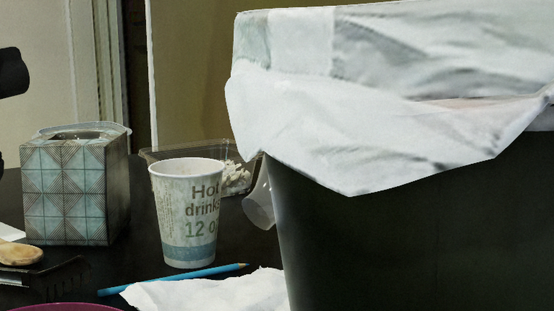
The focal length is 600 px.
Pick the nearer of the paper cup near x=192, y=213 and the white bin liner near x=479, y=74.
the white bin liner
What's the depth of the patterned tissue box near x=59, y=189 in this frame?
around 72.1 cm
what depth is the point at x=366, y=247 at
around 29.9 cm
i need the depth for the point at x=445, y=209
around 27.5 cm
